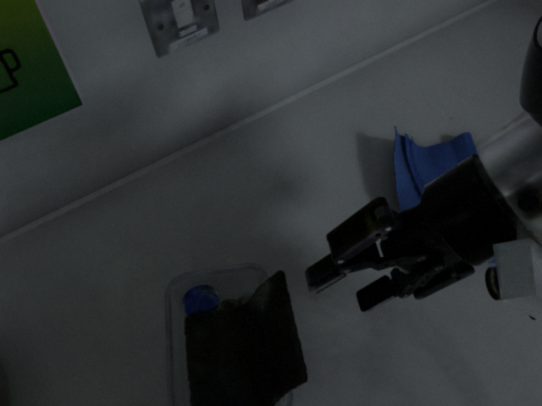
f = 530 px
1. How far does the blue bottle cap located at (195, 303) lie from the point of view of this shot?
That's 0.576 m.
2. How far does point (70, 394) lie from the point of view of this shot?
That's 0.555 m.
3. How far does point (282, 220) lie from the point of view of this shot?
That's 0.676 m.
4. How far does point (304, 200) lie from the point of view of this shot?
That's 0.693 m.
